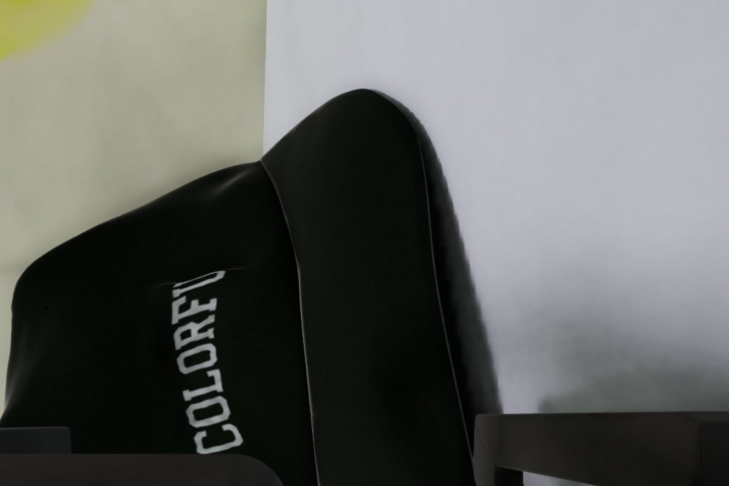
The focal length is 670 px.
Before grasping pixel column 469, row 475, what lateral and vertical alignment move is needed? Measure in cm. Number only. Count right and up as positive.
[4.7, -1.1]
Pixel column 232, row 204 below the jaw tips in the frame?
no
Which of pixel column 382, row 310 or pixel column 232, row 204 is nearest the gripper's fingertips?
pixel column 382, row 310
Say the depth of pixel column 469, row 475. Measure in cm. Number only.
16.1
